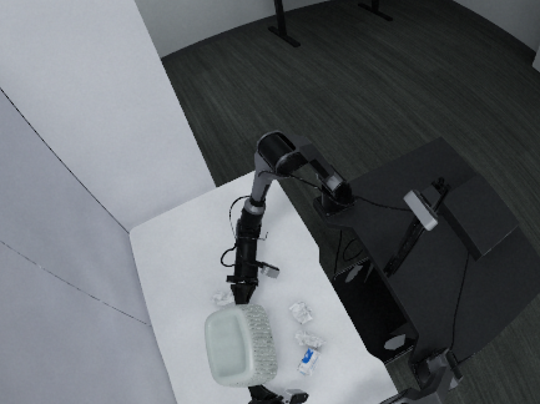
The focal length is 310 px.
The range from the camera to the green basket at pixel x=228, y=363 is 25.2 inches.
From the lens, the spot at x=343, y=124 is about 91.1 inches away.
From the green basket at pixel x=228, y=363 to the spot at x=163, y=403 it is 9.8 inches.
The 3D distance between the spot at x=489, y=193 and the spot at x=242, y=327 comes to 37.4 inches.
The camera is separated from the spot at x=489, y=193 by 36.6 inches.
